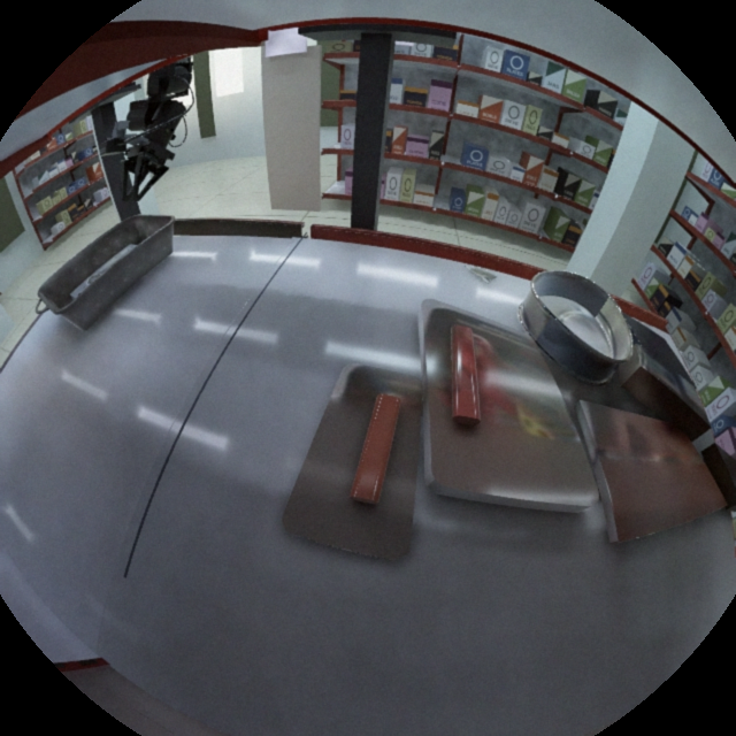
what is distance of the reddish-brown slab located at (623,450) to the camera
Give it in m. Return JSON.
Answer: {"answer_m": 0.225}
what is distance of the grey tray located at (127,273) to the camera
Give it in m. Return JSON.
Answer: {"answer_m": 0.331}
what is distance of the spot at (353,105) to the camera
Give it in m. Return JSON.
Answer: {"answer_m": 1.486}
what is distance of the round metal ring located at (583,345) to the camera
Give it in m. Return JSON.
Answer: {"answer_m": 0.265}
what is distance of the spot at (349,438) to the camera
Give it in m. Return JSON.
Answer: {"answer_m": 0.237}
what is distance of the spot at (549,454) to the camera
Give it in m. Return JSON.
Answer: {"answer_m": 0.214}
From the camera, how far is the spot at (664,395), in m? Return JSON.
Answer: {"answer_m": 0.248}
